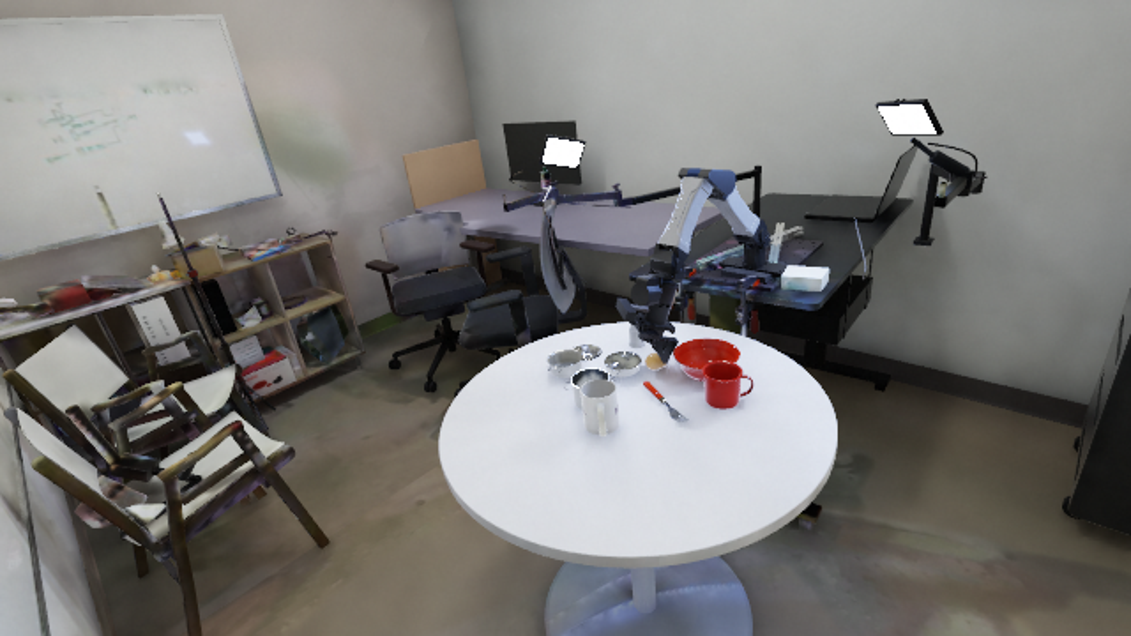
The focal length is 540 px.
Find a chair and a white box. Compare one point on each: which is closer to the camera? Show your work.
Chair: pixel (449, 297), depth ≈ 277.9 cm
White box: pixel (796, 276), depth ≈ 150.5 cm
Comparison: 150.5 < 277.9
Answer: white box
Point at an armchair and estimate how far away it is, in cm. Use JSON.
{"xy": [225, 460], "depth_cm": 192.0}
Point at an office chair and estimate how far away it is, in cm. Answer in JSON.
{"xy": [536, 320], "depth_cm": 252.7}
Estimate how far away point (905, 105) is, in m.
1.226
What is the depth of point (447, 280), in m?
2.954
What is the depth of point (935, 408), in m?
2.307
